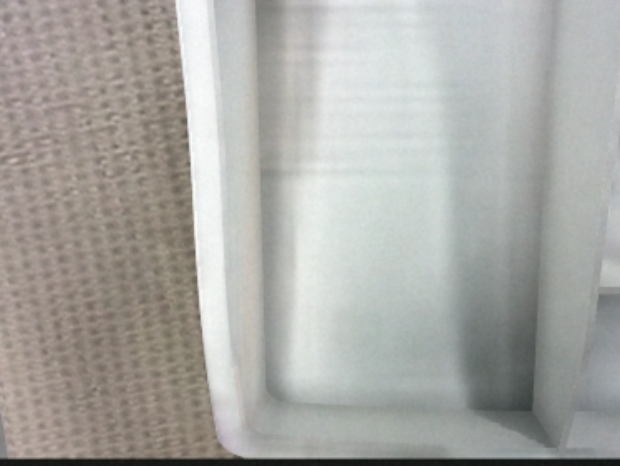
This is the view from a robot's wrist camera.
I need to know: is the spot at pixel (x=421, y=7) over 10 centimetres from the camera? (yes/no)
Yes.
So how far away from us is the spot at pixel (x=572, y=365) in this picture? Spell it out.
Fourteen centimetres.
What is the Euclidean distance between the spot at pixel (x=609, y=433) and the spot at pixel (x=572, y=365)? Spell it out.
Three centimetres.
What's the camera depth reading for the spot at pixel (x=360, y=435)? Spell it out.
Sixteen centimetres.
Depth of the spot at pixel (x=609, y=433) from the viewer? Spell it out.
Sixteen centimetres.
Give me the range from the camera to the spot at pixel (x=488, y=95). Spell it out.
Sixteen centimetres.
